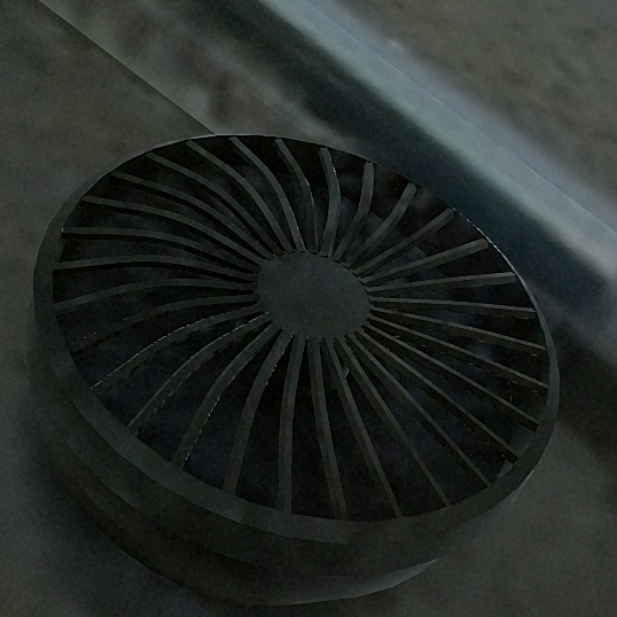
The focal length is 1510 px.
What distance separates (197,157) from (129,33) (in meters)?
0.092

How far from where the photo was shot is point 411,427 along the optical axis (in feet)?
1.484

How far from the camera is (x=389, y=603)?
463 millimetres

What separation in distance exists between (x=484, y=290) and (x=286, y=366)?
0.284ft

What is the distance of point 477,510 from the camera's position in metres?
0.408

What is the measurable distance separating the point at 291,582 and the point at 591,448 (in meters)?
0.165

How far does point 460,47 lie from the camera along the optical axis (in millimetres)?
651

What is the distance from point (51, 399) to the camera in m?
0.409

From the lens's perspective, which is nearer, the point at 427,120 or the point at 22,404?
the point at 22,404

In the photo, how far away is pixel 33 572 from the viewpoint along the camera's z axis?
422 millimetres

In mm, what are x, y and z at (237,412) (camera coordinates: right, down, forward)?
(-20, 30, 430)

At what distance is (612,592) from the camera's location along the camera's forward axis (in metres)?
0.500

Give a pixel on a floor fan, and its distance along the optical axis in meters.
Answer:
[352, 424], 0.406 meters

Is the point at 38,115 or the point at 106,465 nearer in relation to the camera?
the point at 106,465

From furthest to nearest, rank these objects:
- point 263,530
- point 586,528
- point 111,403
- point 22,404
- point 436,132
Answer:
point 436,132 > point 586,528 > point 22,404 > point 111,403 > point 263,530

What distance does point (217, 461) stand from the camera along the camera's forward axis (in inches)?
16.43

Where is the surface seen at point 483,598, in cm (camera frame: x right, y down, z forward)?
(5.5, 9.1, 47.8)

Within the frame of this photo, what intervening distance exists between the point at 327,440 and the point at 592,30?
0.363m
